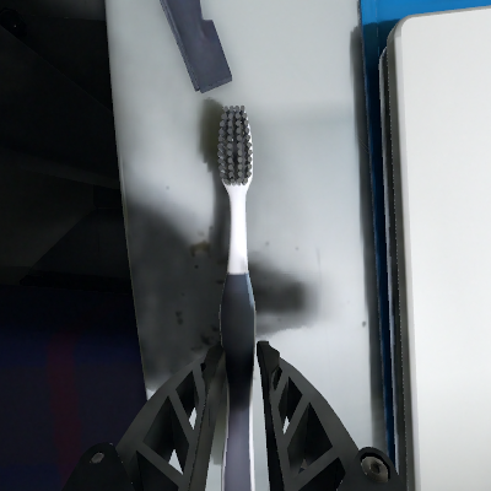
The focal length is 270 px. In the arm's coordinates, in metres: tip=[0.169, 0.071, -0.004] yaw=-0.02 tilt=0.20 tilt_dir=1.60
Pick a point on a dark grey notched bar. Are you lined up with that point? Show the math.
Dark grey notched bar: pixel (209, 53)
Where the gripper would land: (240, 332)
Gap right in the picture ≈ -0.015 m
Gap up in the picture ≈ 0.146 m
Picture right, in the arm's axes = (cos(yaw), sin(yaw)) = (cos(-0.02), sin(-0.02)) = (1.000, -0.020)
Picture up, in the arm's axes = (-sin(yaw), cos(yaw)) = (0.020, 1.000)
Move = gap right × picture right + gap up × picture up = -0.015 × (1.000, -0.020) + 0.146 × (0.020, 1.000) = (-0.012, 0.146) m
Target = tip + move = (0.169, 0.071) + (-0.012, 0.146) = (0.157, 0.217) m
Distance to move = √((-0.012)² + 0.146²) = 0.146 m
Lined up (within 0.02 m)? 0.146 ≥ 0.02, so no
